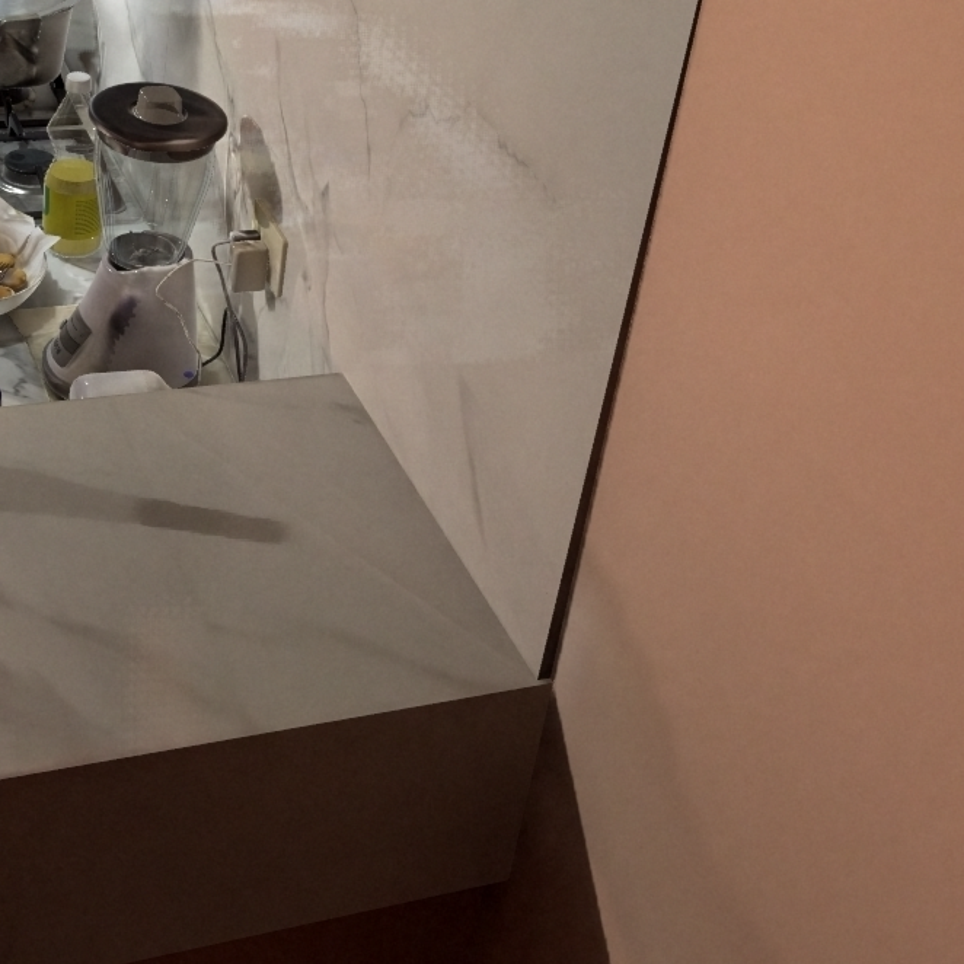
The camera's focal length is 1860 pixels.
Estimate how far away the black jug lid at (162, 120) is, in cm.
204.6
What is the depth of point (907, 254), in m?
1.06
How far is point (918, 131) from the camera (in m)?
1.04
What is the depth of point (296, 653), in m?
1.53
